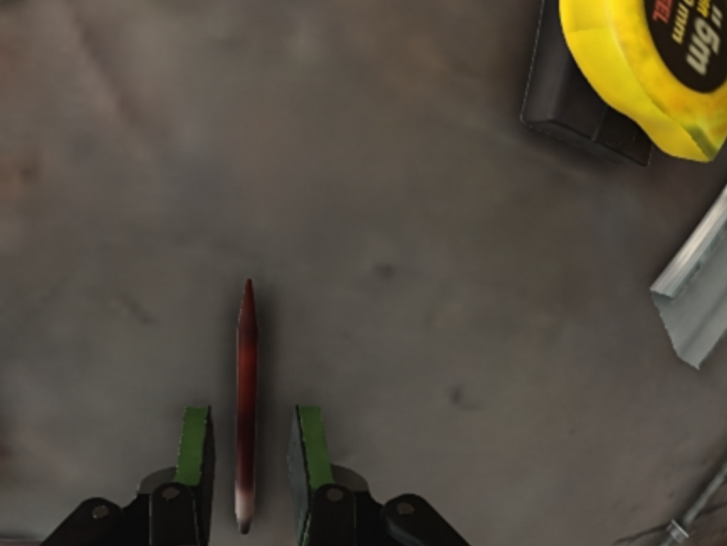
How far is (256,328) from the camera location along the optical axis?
0.157 m

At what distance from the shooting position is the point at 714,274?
20.8 cm

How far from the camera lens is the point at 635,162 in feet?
0.532

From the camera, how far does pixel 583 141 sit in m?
0.164

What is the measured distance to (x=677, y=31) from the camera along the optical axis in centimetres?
11.0

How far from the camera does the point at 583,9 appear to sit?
0.391 feet

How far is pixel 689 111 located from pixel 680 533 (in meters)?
0.250

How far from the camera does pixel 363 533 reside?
0.115m

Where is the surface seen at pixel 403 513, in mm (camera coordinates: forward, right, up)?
(116, 12, -61)

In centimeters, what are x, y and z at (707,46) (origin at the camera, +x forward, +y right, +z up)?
(11.3, 10.4, 7.0)

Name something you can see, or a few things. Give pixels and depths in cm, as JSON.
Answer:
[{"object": "red pencil", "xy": [249, 434], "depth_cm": 16.3}, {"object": "short silver profile offcut", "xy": [695, 299], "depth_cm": 20.8}]

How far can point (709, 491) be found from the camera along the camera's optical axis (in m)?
0.237
